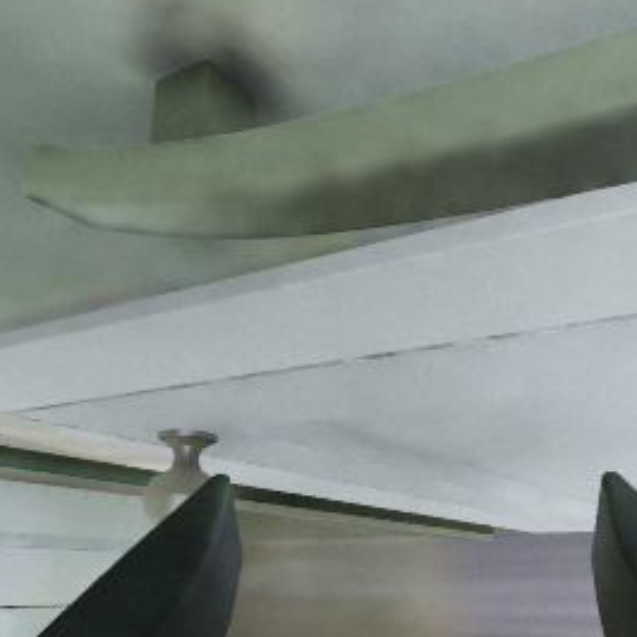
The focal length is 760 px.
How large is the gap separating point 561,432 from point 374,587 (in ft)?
2.222

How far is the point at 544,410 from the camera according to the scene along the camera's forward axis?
0.930ft

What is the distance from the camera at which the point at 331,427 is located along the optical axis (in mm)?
326

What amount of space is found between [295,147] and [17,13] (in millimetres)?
41

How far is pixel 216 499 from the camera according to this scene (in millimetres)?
109

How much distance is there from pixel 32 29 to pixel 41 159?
0.014 metres

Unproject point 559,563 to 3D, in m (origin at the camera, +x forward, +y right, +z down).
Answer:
(0.799, 0.268, 0.274)

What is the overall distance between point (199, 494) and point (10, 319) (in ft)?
0.308

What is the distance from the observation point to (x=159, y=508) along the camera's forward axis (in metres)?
0.271

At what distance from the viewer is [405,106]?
60 millimetres

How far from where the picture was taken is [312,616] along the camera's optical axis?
97.4 cm

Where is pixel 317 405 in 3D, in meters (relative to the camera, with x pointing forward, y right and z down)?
(0.237, 0.000, 0.028)

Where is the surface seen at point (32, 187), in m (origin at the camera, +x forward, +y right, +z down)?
(0.089, -0.029, -0.013)

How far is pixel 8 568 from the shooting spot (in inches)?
34.33

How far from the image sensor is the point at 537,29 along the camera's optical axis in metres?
0.084

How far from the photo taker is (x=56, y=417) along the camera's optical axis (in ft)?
0.887

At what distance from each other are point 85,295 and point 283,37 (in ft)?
0.309
